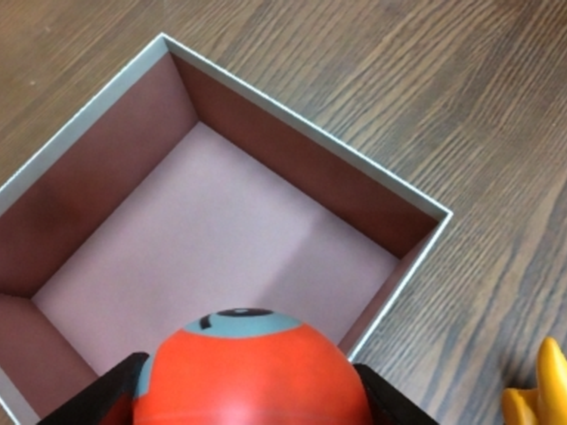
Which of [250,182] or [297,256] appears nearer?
[297,256]

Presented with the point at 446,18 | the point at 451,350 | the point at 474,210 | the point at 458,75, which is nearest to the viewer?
the point at 451,350

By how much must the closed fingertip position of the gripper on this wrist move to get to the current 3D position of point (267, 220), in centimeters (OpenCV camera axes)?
(-0.3, -3.5, 18.0)

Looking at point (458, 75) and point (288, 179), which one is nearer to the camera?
point (288, 179)

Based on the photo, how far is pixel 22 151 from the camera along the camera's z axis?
1.008ft

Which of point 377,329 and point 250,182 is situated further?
point 250,182

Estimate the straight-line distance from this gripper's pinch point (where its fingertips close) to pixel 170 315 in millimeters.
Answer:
176

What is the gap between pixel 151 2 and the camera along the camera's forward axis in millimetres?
357

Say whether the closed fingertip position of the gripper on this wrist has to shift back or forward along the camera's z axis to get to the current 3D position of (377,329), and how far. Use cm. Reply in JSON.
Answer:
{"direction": "forward", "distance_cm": 15.4}

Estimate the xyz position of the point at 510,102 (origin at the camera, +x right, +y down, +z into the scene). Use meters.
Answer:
(0.166, -0.081, 0.299)

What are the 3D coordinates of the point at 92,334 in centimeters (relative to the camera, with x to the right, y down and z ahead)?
(-13.1, 8.3, 25.0)

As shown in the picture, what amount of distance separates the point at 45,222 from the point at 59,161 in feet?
0.147

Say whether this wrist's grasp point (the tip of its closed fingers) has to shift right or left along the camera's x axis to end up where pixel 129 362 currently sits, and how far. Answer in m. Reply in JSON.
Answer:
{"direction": "left", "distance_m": 0.025}

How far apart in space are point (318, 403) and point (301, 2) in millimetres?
356

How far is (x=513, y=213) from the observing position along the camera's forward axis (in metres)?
0.269

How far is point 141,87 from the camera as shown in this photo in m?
0.231

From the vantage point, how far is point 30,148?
1.010 ft

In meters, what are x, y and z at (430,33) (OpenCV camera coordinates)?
(0.119, -0.147, 0.325)

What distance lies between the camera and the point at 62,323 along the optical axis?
25.3cm

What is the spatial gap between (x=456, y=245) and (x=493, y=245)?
23 millimetres

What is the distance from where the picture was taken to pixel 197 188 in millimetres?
284

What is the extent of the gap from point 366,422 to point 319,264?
0.187 m

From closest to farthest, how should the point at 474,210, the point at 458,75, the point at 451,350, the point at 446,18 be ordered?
the point at 451,350 → the point at 474,210 → the point at 458,75 → the point at 446,18

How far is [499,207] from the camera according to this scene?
271mm

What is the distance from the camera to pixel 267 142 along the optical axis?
0.812 feet

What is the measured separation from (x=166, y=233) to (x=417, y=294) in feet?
0.578
